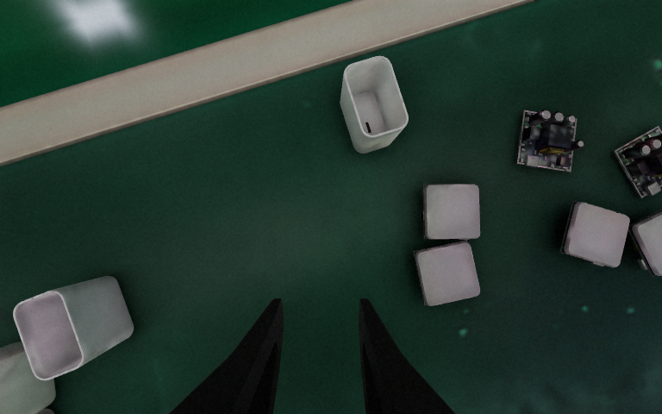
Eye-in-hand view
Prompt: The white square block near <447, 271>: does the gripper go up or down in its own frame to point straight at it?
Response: down

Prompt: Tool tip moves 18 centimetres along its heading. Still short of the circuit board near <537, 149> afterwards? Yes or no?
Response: no

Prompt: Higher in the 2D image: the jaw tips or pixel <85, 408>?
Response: the jaw tips

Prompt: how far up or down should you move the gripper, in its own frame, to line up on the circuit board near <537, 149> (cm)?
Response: up 2.4 centimetres

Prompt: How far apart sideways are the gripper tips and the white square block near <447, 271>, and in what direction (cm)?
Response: right 7.9 centimetres

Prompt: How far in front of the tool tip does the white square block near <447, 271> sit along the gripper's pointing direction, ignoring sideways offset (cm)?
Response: 6.0 centimetres

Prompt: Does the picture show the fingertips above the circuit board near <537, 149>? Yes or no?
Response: no

